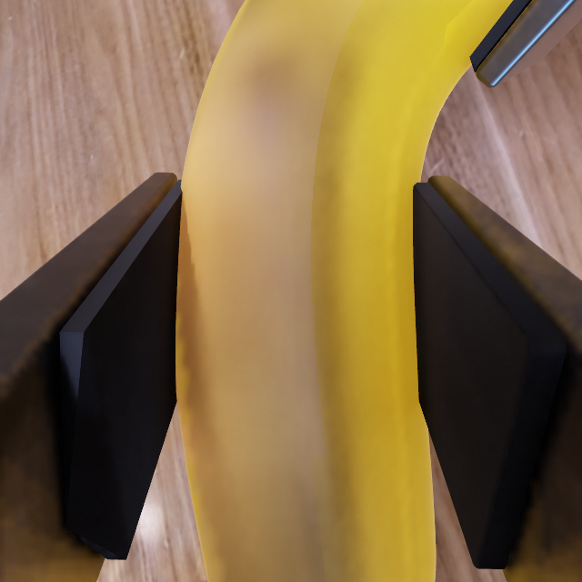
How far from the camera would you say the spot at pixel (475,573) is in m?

0.198 m

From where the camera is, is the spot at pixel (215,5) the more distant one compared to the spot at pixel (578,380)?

yes

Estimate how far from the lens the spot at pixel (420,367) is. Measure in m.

0.080 m

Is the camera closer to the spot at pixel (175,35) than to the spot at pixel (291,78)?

no

